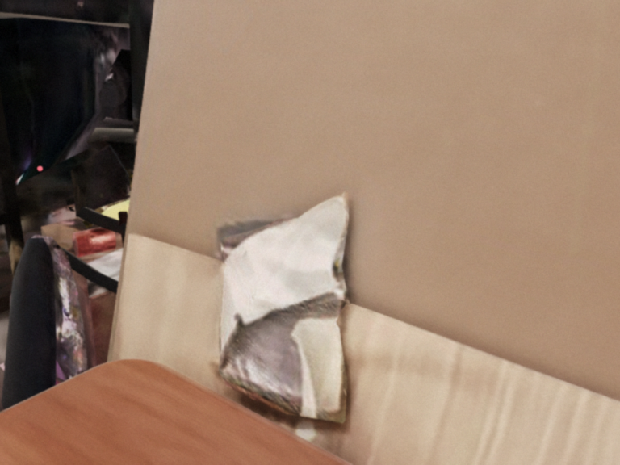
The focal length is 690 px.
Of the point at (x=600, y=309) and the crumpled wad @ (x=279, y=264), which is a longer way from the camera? the crumpled wad @ (x=279, y=264)
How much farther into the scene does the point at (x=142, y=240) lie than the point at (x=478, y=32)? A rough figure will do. 3 inches
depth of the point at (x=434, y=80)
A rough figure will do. 7 inches
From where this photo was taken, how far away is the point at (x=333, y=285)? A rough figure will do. 7 inches
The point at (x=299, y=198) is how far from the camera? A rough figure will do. 8 inches
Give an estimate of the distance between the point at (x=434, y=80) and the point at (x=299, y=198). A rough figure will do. 2 inches
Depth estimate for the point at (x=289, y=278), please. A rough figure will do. 7 inches
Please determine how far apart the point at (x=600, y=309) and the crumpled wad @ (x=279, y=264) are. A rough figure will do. 3 inches
